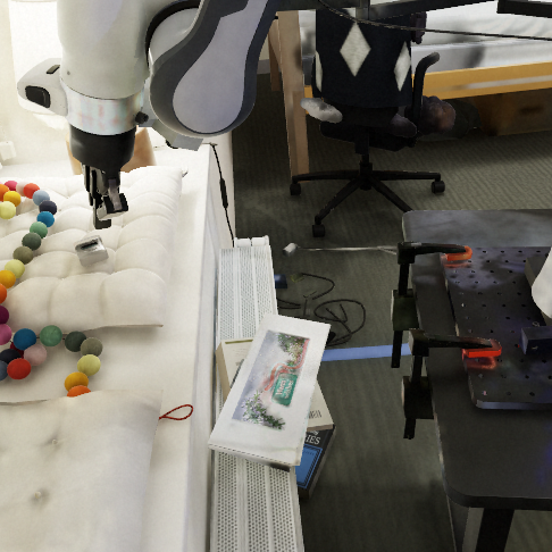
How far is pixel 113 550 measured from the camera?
48.5 centimetres

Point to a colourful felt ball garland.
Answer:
(27, 357)

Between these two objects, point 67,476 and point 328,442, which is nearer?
point 67,476

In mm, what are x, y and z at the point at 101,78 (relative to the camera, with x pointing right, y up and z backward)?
(-176, 199, -595)

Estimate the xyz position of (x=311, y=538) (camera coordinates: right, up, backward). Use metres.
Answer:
(0.080, -0.589, -1.324)

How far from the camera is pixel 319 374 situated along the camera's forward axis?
5.733 feet

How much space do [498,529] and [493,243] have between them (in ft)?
1.637

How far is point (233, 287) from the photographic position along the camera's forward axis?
120.7cm

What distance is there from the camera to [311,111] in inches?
89.05

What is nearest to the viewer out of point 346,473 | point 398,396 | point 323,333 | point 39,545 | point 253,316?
point 39,545

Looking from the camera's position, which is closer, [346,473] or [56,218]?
[56,218]

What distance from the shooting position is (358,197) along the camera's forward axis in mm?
2645

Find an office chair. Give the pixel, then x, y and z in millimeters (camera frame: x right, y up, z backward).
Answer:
(352,59), at (267, 753, -2048)

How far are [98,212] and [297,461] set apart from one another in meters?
0.427

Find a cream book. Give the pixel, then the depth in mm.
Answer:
(231, 357), 977 mm

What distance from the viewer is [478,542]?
103.7 cm

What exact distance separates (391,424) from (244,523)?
876mm

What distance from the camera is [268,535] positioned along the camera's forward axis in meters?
0.756

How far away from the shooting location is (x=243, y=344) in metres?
1.003

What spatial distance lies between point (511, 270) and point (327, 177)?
5.953 feet
